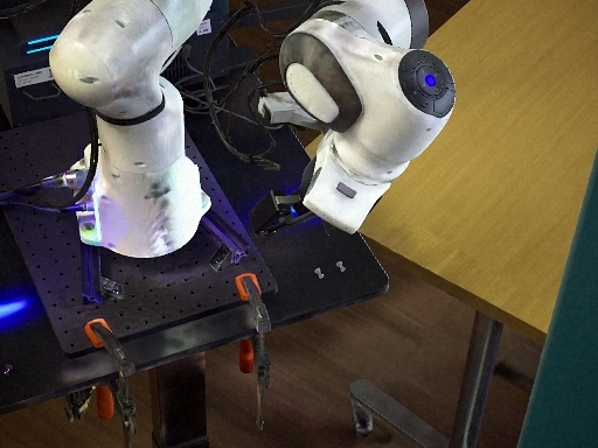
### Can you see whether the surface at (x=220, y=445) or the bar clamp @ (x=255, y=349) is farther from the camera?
the surface at (x=220, y=445)

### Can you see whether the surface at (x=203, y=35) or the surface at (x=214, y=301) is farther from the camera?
the surface at (x=203, y=35)

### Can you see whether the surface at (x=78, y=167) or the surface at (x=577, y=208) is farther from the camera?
the surface at (x=577, y=208)

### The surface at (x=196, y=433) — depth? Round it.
202 cm

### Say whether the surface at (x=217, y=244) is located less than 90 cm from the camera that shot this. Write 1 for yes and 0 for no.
0

